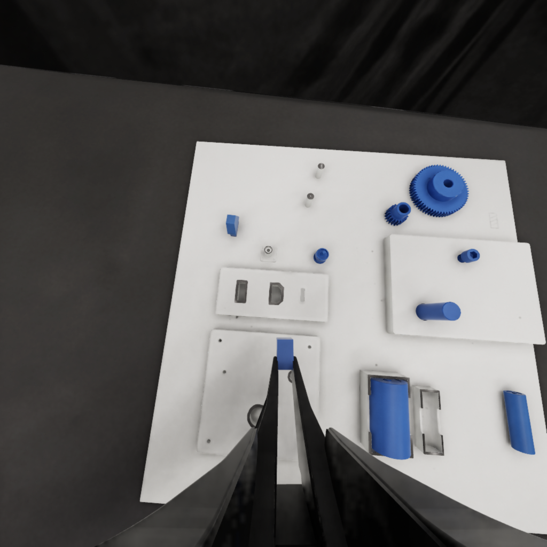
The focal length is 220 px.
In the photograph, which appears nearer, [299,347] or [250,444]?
[250,444]

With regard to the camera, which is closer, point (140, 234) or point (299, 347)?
point (299, 347)

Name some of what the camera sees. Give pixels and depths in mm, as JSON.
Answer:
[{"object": "thin blue cylinder", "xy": [518, 402], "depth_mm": 209}, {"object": "small blue gear", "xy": [400, 209], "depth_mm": 251}, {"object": "large blue gear", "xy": [440, 181], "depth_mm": 247}, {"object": "blue peg", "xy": [451, 313], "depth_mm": 190}, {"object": "thick blue cylinder", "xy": [396, 419], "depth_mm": 188}]

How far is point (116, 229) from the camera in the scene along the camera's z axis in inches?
10.35

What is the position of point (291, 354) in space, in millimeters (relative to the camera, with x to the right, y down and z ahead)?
(13, 59, 162)

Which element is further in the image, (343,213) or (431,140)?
(431,140)

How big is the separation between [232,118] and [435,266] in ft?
0.998

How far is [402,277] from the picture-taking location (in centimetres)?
23.2

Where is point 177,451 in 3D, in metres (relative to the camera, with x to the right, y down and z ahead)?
(-0.092, 0.170, 0.213)

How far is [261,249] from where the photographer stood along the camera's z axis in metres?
0.250

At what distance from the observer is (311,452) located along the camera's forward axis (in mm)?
111

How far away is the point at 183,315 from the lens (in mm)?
237

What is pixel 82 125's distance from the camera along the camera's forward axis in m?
0.291

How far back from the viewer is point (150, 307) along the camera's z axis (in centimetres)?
24.5

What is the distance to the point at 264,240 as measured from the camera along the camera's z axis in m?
0.254

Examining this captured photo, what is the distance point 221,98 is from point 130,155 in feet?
0.468

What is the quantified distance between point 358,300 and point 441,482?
0.596 feet

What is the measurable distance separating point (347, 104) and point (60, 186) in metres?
0.381
